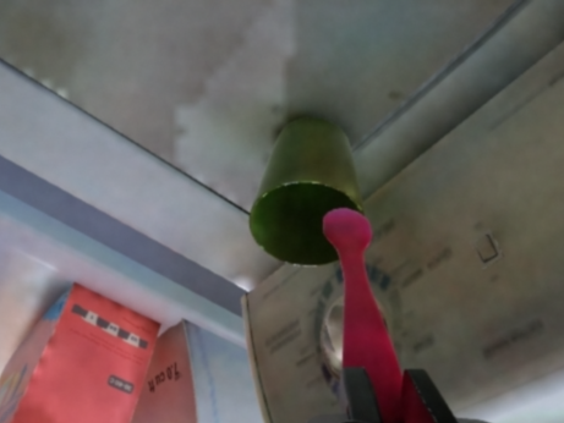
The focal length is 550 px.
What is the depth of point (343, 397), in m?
0.158
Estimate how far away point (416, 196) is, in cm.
38.7
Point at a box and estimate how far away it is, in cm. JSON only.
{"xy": [74, 410], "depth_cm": 49.2}
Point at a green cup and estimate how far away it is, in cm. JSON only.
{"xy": [312, 157], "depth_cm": 35.0}
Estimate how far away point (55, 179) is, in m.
0.454
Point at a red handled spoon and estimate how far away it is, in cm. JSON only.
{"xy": [381, 357], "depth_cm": 18.7}
